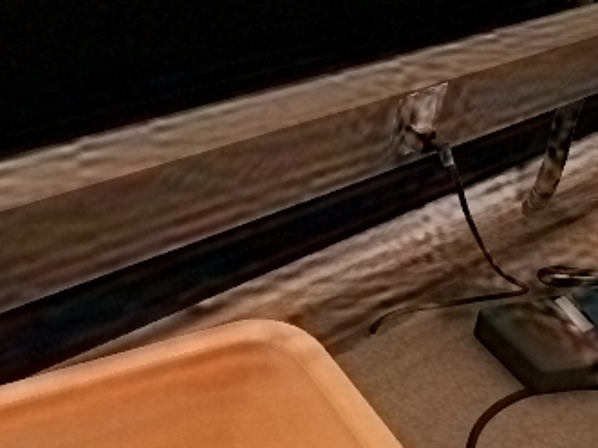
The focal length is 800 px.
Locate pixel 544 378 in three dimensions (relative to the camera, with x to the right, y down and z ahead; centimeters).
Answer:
(33.5, 21.6, 116.4)

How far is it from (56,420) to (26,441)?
0.015 metres

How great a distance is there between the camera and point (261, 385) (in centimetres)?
36.6

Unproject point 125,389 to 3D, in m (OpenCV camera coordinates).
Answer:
(-0.074, 0.071, 0.337)

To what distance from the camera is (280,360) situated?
35.8cm

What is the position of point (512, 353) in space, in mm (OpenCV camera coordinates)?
(301, 188, 1201)

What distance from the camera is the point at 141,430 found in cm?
35.0

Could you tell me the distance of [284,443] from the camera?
368mm

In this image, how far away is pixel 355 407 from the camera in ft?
1.075

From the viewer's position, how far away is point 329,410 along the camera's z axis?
13.10 inches

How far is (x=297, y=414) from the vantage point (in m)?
0.357

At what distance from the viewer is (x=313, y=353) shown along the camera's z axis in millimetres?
352

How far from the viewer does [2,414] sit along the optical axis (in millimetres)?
311
